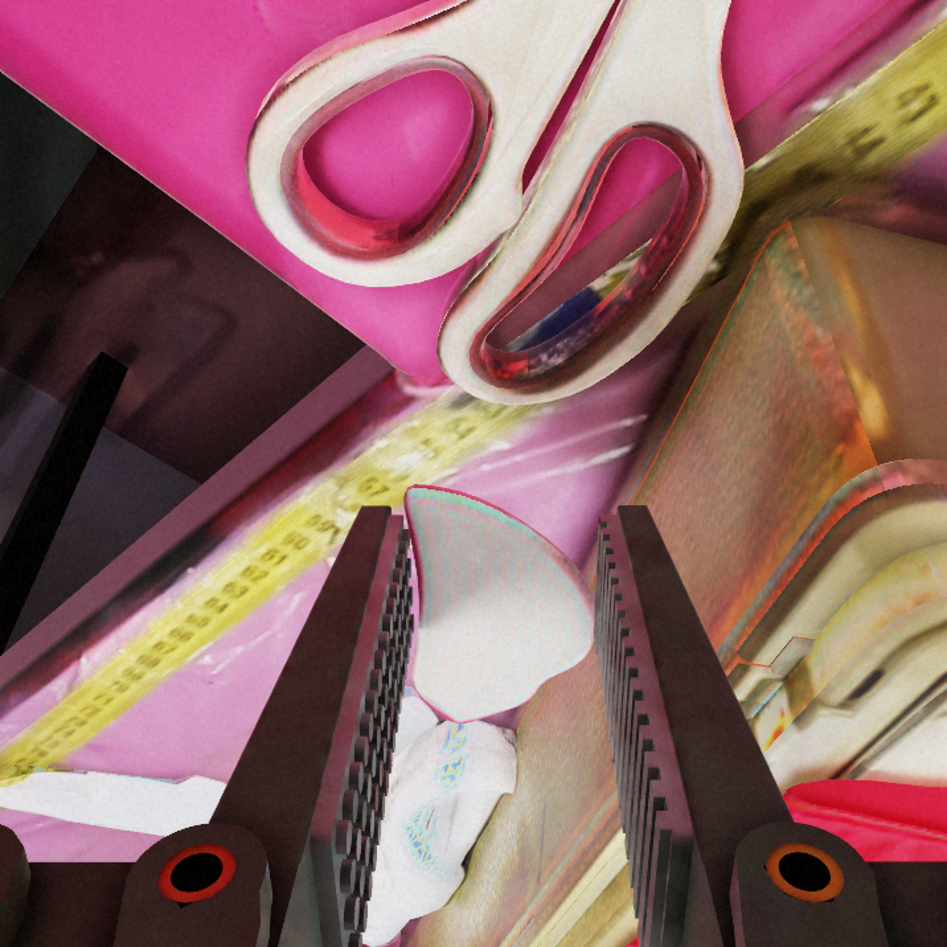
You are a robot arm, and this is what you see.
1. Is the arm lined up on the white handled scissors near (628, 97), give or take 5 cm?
Nope.
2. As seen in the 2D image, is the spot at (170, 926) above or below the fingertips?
Below.
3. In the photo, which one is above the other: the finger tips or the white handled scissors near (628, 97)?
The white handled scissors near (628, 97).
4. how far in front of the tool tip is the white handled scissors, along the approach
About 3.2 cm.
